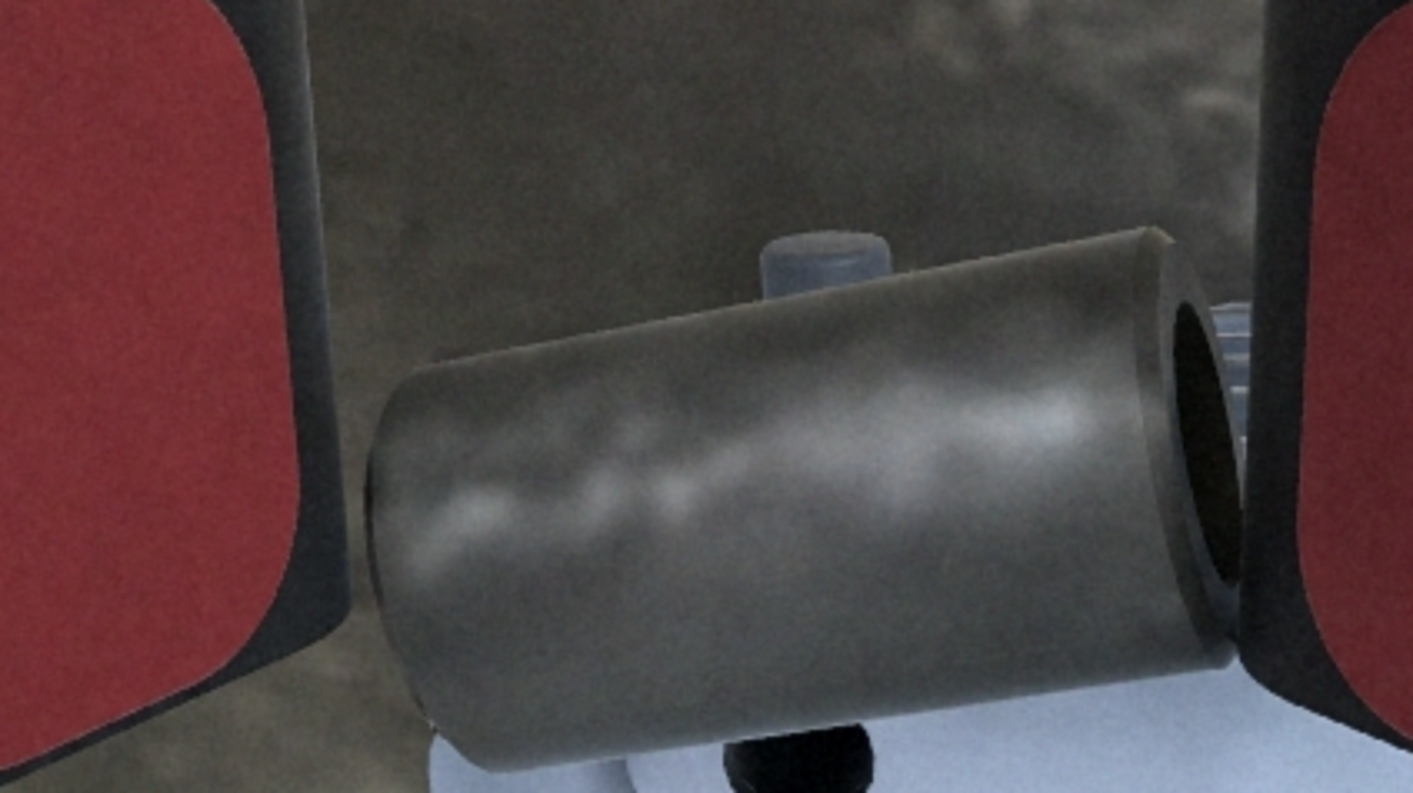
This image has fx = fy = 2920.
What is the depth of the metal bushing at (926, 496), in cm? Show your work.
Real size ≈ 4.8 cm
Edges: (377, 602), (1238, 437)
Size in pixels = √((1238 − 377)² + (602 − 437)²) = 877 px
Depth = focal length × real size ÷ size in pixels = 2920 × 4.8 ÷ 877 = 16.0 cm
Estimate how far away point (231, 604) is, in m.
0.144
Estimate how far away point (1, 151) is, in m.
0.126
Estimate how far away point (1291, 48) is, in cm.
13.7
